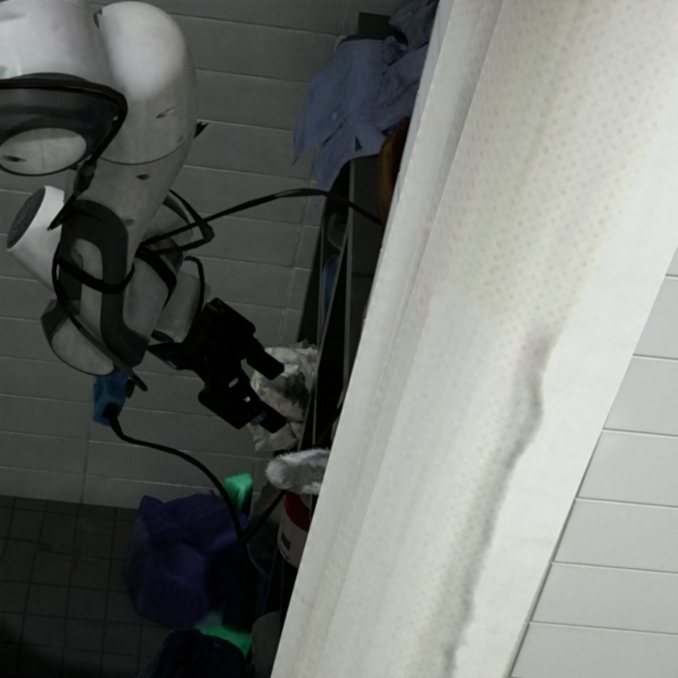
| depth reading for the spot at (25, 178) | 2.6 m |
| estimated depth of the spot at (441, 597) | 1.2 m |
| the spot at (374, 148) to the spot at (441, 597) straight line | 1.0 m |
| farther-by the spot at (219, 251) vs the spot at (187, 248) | 0.8 m |
